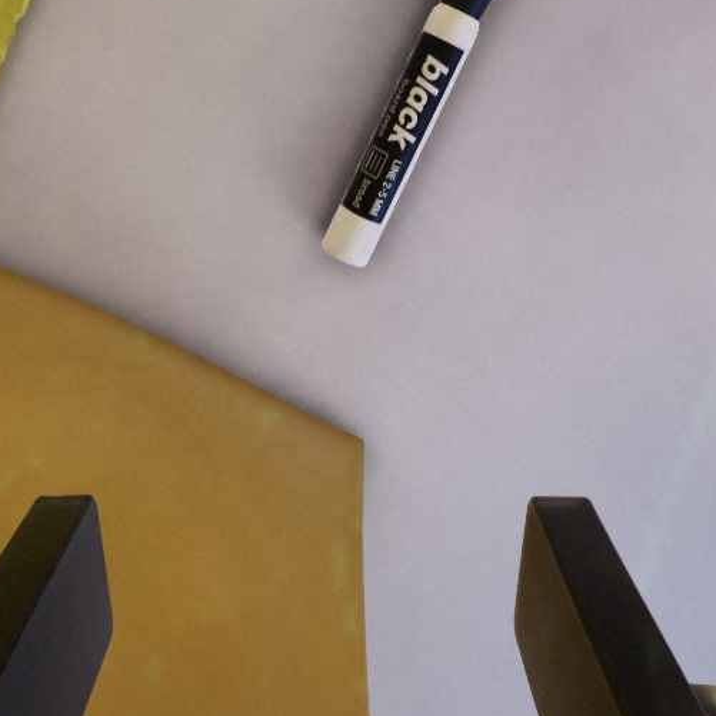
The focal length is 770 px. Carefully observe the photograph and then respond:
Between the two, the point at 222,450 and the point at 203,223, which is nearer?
the point at 222,450

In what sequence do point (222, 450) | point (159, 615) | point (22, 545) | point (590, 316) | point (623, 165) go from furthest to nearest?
point (590, 316) → point (623, 165) → point (222, 450) → point (159, 615) → point (22, 545)

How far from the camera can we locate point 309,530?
0.826 feet

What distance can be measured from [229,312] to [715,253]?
189 millimetres

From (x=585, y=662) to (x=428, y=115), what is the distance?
217mm

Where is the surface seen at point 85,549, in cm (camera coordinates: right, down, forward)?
(-3.1, 2.2, 8.6)

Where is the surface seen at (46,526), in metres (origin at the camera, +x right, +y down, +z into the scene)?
(-0.034, 0.018, 0.083)

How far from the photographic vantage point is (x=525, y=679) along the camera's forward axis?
38.3 cm

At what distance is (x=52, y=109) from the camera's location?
0.890 feet

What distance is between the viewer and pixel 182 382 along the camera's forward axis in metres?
0.286

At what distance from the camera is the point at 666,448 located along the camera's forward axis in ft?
1.088

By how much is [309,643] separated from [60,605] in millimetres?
140

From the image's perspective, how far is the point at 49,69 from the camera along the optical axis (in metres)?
0.266

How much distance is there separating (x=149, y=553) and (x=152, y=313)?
0.407 ft

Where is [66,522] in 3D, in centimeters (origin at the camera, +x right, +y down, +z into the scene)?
(-3.2, 1.8, 8.3)

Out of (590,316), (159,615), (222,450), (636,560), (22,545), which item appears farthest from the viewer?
(636,560)

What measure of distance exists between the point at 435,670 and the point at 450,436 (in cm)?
13.1

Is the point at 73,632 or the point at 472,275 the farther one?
the point at 472,275

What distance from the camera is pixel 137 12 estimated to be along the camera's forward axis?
0.850ft

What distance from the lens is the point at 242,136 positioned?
27.6 centimetres

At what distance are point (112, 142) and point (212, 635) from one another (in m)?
0.179

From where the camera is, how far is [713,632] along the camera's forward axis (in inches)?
14.67

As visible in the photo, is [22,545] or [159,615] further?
[159,615]
